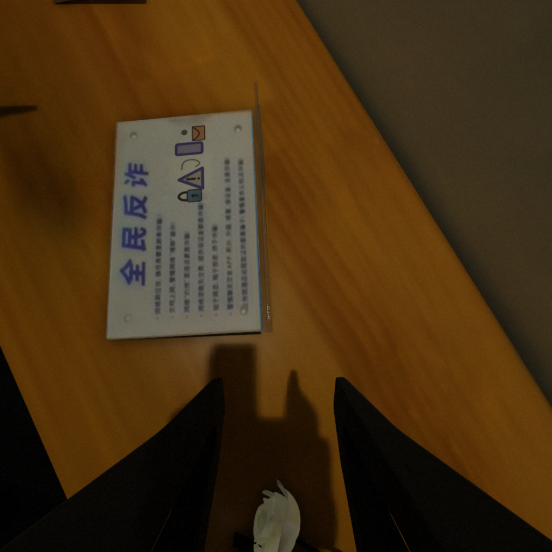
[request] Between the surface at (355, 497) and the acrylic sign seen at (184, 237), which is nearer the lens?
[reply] the surface at (355, 497)
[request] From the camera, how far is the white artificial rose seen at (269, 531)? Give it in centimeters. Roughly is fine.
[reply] 16 centimeters
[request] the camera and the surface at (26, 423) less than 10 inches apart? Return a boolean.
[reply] false
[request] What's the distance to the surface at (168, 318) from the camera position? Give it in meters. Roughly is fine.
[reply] 0.19 meters
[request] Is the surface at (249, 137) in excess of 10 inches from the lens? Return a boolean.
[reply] false
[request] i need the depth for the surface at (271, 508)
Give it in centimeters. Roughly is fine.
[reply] 17 centimeters
